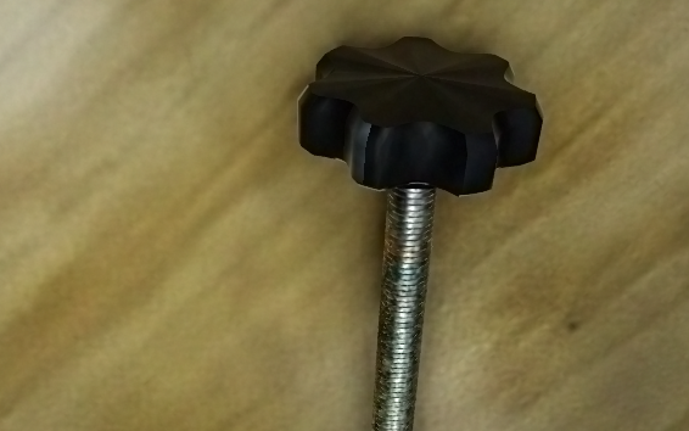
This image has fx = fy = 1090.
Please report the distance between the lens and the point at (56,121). 18.1 centimeters
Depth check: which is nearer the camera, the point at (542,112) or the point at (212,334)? the point at (542,112)
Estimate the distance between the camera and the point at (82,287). 19.4 centimeters
